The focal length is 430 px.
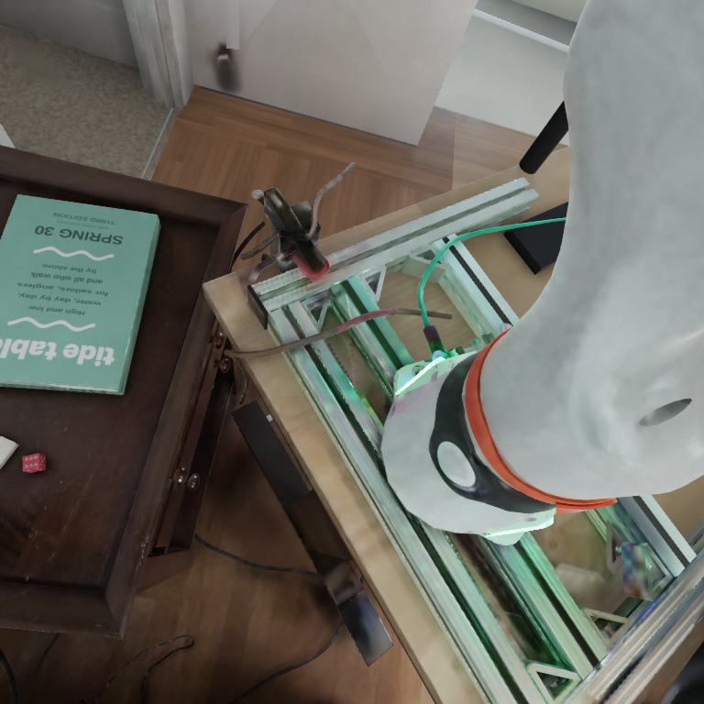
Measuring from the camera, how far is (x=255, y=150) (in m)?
1.53

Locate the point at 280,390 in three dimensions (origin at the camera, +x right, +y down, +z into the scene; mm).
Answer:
(-75, 40, 454)

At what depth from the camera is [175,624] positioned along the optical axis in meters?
0.95

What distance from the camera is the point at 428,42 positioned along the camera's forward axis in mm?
1360

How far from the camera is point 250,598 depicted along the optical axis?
3.293 feet

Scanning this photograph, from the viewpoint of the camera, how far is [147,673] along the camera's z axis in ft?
2.99

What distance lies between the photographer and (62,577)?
16.11 inches

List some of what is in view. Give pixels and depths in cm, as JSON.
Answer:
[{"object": "teal book", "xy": [65, 285], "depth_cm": 49.3}]

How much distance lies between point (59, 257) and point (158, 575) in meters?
0.44

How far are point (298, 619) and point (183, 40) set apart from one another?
5.687 ft

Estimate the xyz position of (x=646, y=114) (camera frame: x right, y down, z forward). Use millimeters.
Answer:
(82, -66, 120)

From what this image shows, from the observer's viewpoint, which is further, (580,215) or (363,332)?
(363,332)

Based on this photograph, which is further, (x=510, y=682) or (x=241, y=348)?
(x=241, y=348)

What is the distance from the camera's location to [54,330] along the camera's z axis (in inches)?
18.51

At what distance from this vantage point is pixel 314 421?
17.67 inches

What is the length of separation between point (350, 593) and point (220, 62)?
5.525 feet

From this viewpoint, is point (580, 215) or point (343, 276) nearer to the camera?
point (580, 215)

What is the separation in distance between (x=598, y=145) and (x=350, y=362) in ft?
1.19
